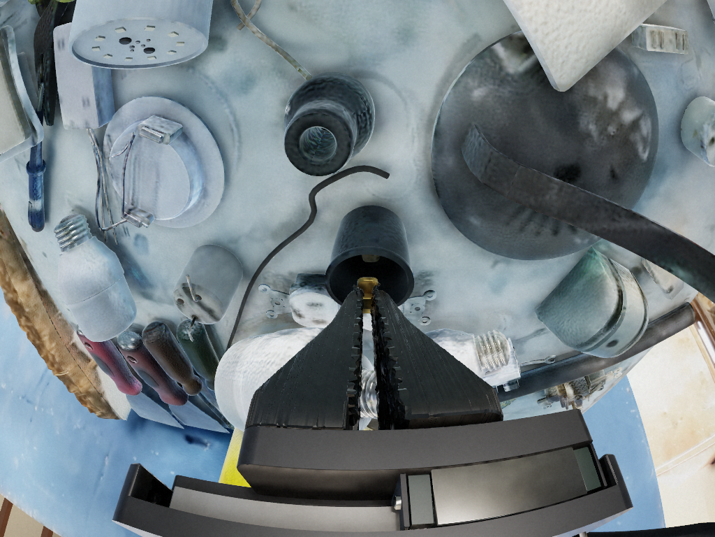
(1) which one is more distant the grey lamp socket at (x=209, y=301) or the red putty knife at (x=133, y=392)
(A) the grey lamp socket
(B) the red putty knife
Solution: (B) the red putty knife
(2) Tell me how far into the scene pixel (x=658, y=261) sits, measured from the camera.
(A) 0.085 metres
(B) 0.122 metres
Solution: (A) 0.085 metres
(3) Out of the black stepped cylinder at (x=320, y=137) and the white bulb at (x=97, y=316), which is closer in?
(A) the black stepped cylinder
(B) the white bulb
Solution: (A) the black stepped cylinder
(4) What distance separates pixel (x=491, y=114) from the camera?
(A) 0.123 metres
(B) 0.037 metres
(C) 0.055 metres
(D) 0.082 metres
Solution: (A) 0.123 metres
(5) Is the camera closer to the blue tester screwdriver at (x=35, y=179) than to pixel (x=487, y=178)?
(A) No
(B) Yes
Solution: (A) No
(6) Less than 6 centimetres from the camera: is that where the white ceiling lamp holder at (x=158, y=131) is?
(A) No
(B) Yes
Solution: (A) No
